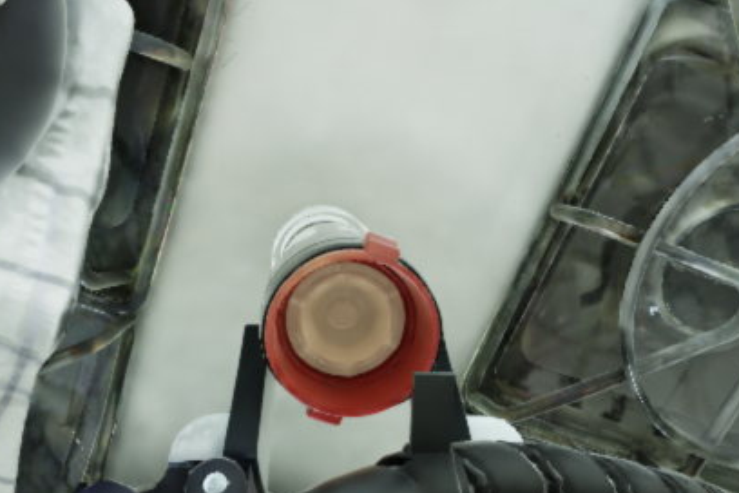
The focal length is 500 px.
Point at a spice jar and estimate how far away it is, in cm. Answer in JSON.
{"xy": [348, 301], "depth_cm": 12.9}
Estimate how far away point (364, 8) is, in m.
0.21
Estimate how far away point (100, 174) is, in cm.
19.2
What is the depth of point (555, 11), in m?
0.22
